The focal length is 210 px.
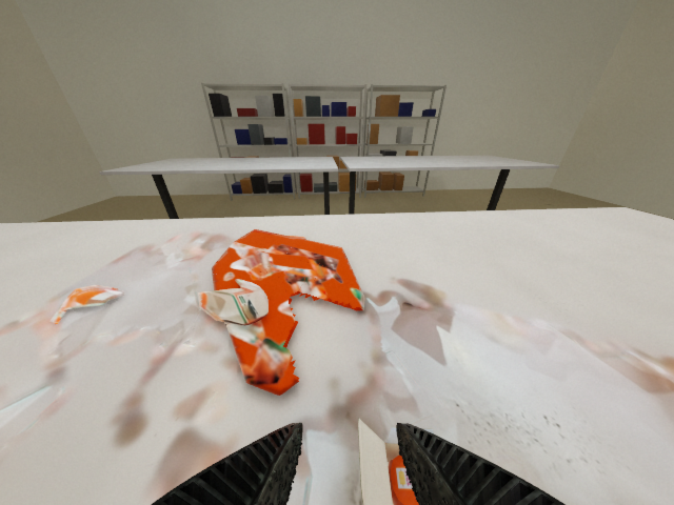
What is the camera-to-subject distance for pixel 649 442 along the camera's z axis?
227 millimetres

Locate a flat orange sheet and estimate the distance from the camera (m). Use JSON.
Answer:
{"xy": [261, 344], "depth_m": 0.315}

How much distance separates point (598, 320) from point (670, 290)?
244 millimetres

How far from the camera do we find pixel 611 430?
9.29 inches

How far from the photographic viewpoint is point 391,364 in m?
0.30

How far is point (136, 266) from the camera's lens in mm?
525

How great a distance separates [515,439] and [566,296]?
0.35 m

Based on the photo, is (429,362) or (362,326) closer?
(429,362)

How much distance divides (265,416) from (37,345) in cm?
39.5

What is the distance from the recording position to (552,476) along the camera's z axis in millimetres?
205

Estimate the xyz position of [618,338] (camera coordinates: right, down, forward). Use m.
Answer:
(0.450, 0.137, 0.341)

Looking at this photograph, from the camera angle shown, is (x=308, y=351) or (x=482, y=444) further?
(x=308, y=351)

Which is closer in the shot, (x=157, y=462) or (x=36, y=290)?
(x=157, y=462)

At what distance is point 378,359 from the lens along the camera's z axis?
0.31m

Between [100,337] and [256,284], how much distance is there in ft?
0.81

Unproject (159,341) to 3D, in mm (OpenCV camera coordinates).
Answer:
(-281, 141, 338)

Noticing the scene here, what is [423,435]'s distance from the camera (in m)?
0.08

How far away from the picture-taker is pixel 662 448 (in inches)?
8.76
